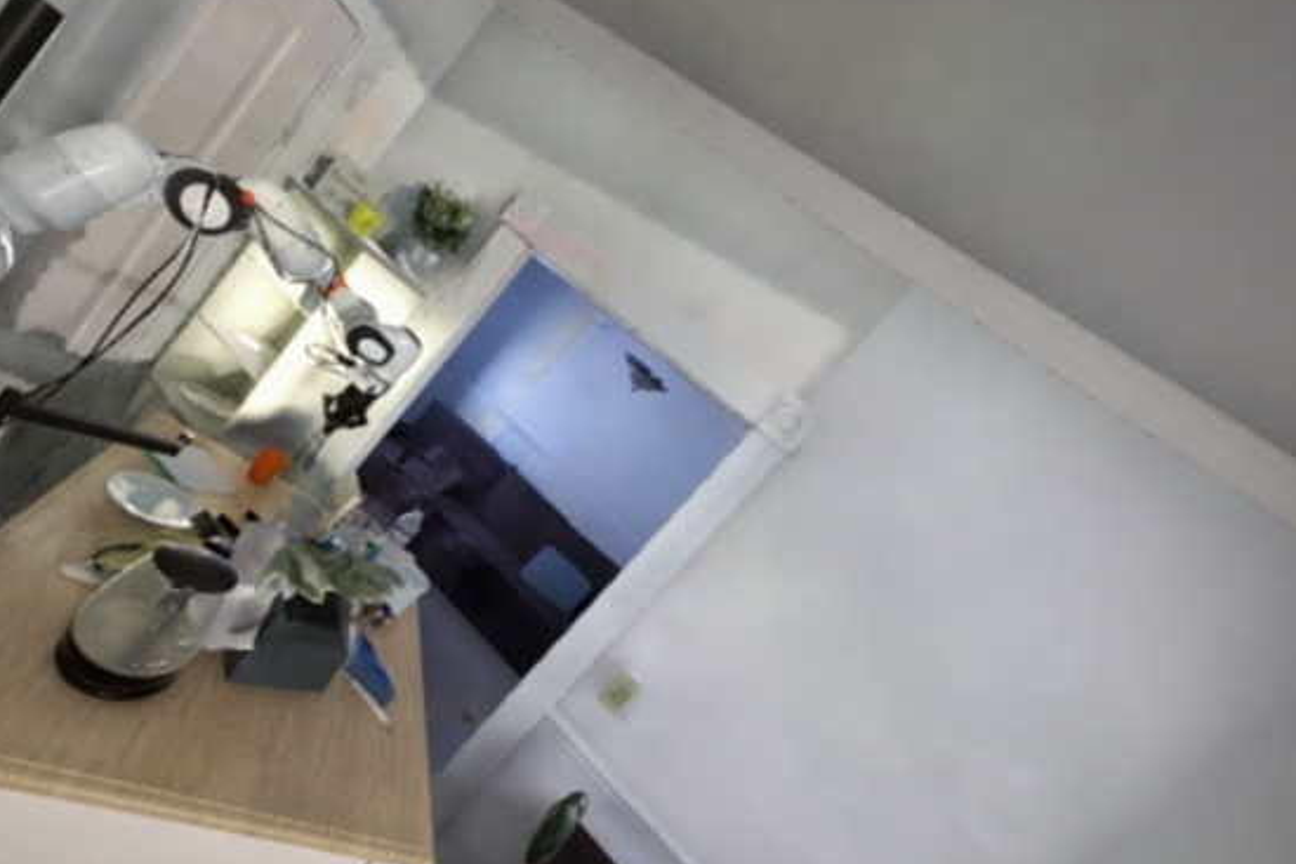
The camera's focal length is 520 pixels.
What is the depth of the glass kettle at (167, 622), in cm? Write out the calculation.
True size ≈ 14.9 cm
Opposite edges: (119, 574), (196, 651)
Size in the image = √((196 − 119)² + (651 − 574)²) = 109 px
Distance = focal length × true size / size in the image = 520 × 14.9 / 109 = 71.1 cm
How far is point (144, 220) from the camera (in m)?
1.508
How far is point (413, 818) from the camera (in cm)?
94.7
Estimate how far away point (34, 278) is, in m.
1.415
